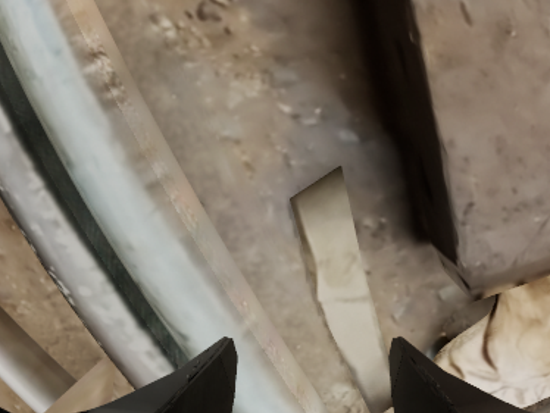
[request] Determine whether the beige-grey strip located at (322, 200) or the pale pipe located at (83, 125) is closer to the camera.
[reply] the pale pipe
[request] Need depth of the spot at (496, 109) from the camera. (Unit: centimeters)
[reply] ~18.6 centimeters
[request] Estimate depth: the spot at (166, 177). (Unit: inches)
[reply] ~8.2 inches
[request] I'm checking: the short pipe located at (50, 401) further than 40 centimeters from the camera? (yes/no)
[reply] no
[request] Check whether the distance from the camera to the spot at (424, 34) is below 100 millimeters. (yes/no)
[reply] no
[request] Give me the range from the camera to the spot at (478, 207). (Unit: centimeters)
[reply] ~19.7 centimeters
